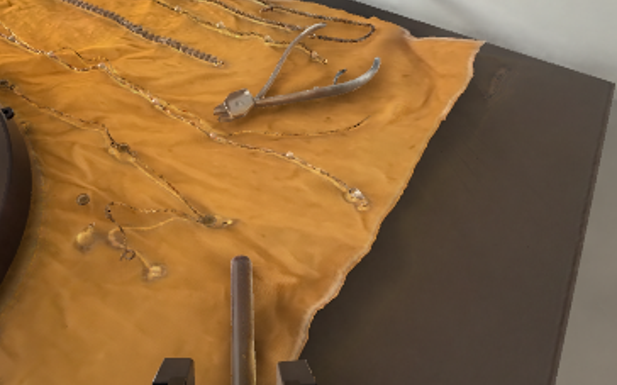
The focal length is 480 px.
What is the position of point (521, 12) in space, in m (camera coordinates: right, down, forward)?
(0.120, -0.104, 0.310)

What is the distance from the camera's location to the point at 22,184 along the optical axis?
0.194m

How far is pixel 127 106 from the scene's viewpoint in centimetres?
23.7

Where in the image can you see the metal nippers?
[241, 99]

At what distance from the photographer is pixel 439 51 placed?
279 millimetres

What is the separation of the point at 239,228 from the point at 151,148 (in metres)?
0.063

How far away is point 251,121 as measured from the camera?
244mm

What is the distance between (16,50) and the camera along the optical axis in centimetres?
25.6

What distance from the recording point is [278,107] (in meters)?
0.253

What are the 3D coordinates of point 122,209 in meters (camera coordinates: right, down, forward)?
(-0.084, 0.008, 0.203)

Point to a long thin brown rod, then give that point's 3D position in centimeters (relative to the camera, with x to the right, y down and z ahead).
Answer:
[244,304], at (-2.5, 4.2, 17.4)

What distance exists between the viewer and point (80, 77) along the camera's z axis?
0.240 meters

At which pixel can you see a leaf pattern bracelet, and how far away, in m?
[202, 56], 0.269 m

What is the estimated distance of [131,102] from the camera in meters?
0.238
